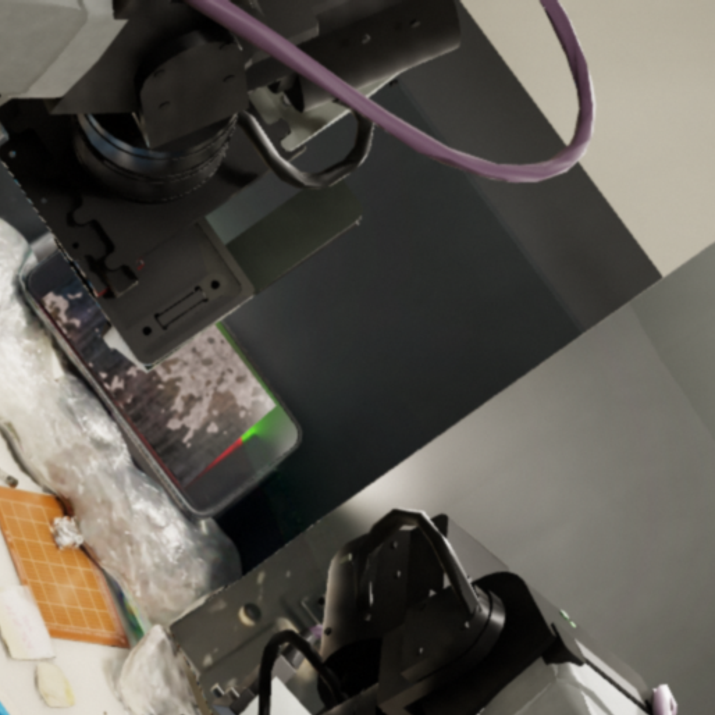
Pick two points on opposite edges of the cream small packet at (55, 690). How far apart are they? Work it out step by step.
True size ≈ 2.6 cm
Edges: (41, 662), (64, 707)
Apparent size = √((64 - 41)² + (707 - 662)²) = 51 px
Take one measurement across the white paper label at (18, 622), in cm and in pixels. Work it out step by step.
True size ≈ 4.3 cm
Edges: (3, 585), (35, 660)
Apparent size = √((35 - 3)² + (660 - 585)²) = 82 px
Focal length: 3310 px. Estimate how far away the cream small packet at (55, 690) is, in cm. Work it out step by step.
Distance = focal length × true size / apparent size = 3310 × 2.6 / 51 = 168.7 cm
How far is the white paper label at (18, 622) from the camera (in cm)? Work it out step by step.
Distance = focal length × true size / apparent size = 3310 × 4.3 / 82 = 173.6 cm
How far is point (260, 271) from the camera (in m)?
1.208
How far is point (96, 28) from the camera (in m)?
0.986
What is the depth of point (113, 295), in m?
1.198
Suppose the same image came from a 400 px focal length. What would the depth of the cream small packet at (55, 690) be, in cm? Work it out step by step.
Distance = focal length × true size / apparent size = 400 × 2.6 / 51 = 20.4 cm
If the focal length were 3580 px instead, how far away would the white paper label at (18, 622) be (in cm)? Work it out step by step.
Distance = focal length × true size / apparent size = 3580 × 4.3 / 82 = 187.7 cm
